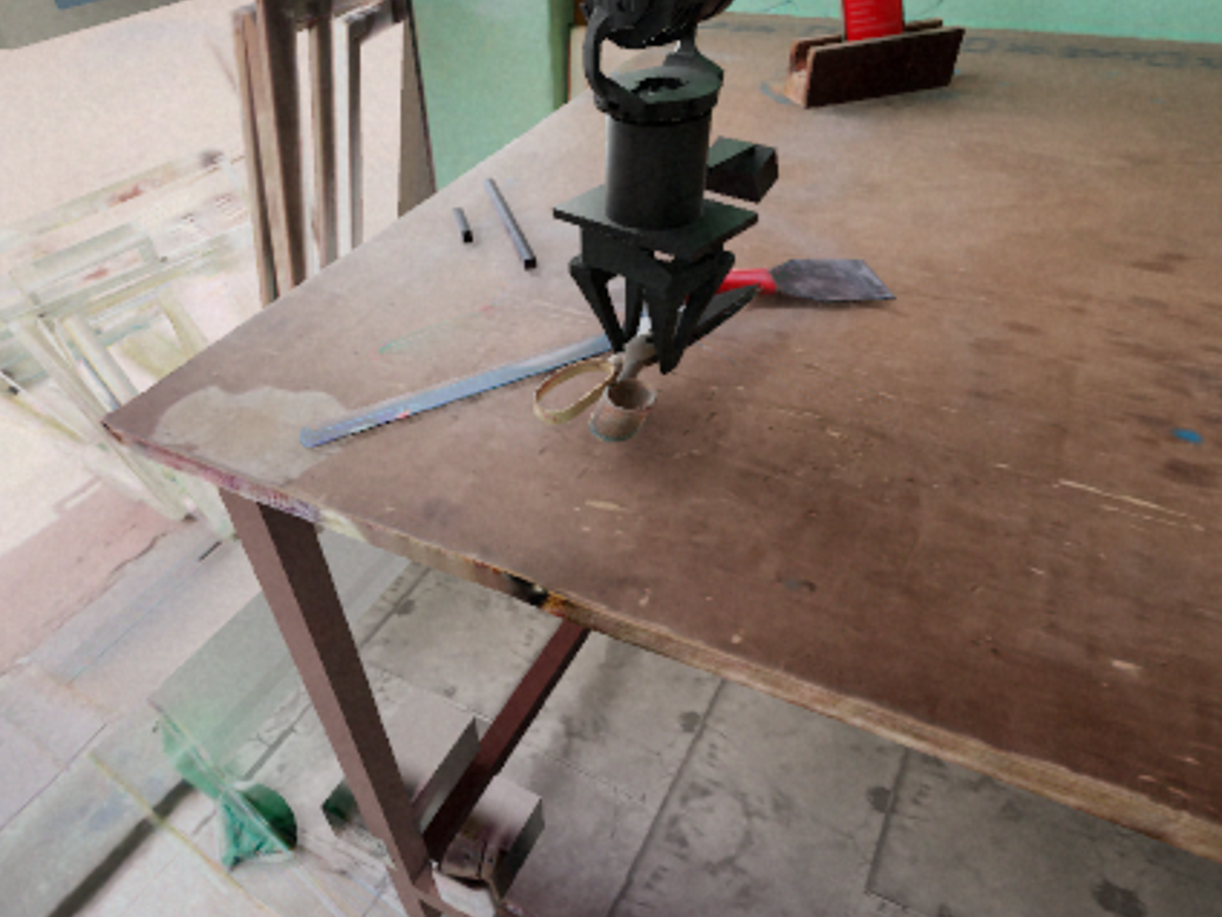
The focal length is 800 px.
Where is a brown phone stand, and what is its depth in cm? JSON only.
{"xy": [926, 61], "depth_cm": 93.2}
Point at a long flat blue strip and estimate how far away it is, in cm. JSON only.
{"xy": [534, 361], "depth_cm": 58.3}
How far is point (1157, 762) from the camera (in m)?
0.334
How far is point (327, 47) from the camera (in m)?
1.368
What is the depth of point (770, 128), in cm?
90.0
